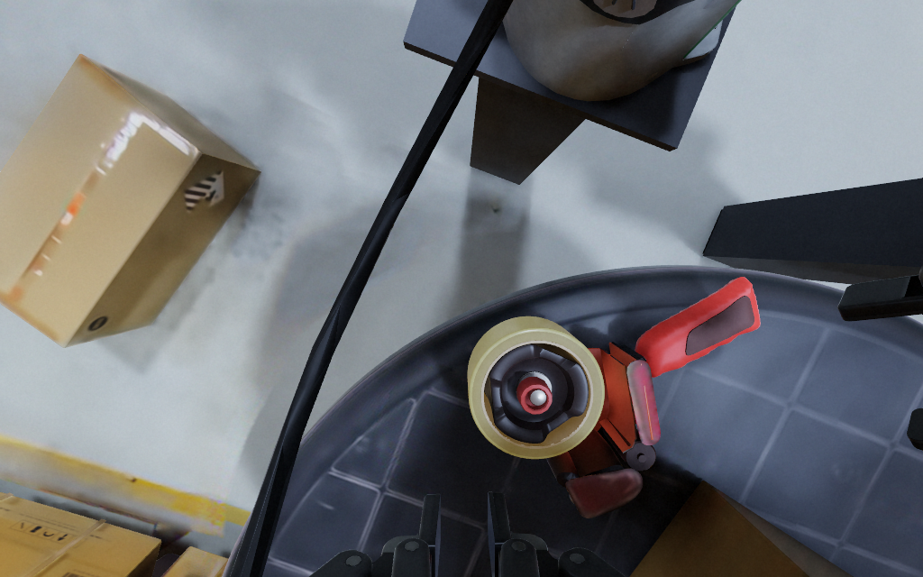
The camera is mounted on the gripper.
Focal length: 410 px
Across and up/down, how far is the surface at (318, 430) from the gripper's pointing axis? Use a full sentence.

The alignment correction needed for the surface at (318, 430) in gripper coordinates is 13.2cm to the left and 3.1cm down.

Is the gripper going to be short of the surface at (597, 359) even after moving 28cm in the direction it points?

No.

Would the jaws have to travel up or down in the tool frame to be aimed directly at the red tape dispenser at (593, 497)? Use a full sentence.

To aim directly at the red tape dispenser at (593, 497), the end effector must shift, in its own frame, down.

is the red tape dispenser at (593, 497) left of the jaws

No.

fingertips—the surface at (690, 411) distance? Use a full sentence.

Distance from the claw tips to the surface at (690, 411) is estimated at 26.7cm.

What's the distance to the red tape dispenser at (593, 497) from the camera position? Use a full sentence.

From where the picture was taken, the red tape dispenser at (593, 497) is about 29.9cm away.

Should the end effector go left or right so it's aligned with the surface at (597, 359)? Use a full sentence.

From the hand's current position, the surface at (597, 359) is to the right.

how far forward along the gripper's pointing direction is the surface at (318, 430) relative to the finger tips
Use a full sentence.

In the gripper's forward direction, the gap from the tips to the surface at (318, 430) measures 19.1cm.

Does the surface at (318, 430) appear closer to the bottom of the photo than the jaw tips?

No.

